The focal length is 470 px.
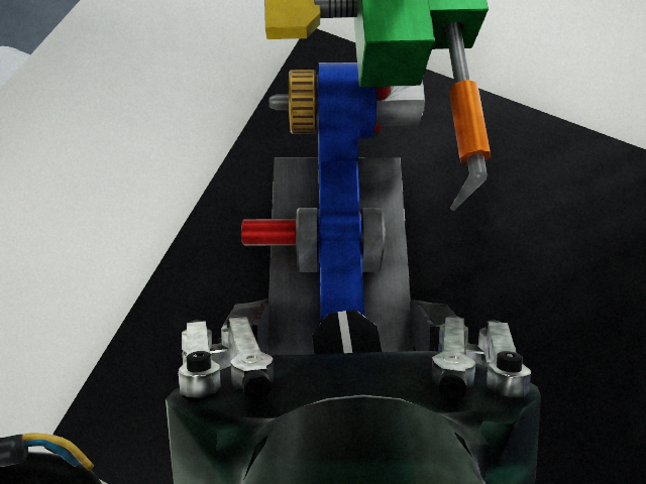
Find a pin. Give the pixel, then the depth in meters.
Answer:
(282, 237), 0.208 meters

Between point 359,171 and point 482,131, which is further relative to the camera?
point 359,171

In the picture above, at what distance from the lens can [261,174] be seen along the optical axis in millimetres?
269

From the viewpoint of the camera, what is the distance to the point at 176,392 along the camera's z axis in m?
0.120

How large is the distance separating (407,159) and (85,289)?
0.198 meters

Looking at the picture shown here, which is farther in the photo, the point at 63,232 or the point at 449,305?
the point at 63,232

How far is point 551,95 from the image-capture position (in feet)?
1.039

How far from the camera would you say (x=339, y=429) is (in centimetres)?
8.1

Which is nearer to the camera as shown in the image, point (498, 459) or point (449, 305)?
point (498, 459)

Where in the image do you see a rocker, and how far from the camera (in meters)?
[342,229], 0.204 meters

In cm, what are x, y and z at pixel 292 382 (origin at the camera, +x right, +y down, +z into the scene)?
(-0.8, 3.7, 12.4)

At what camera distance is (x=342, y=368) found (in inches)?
5.19

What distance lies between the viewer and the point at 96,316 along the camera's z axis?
0.263m

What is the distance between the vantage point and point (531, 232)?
25.7 cm

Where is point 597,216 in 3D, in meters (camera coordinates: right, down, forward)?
(0.151, -0.014, 0.261)

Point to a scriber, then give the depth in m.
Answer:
[469,145], 0.143 m

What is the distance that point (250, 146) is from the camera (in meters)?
0.276

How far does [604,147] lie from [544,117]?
0.124 feet

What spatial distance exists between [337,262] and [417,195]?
86mm

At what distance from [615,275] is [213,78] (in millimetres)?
271

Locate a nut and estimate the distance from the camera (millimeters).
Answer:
(302, 79), 205 millimeters
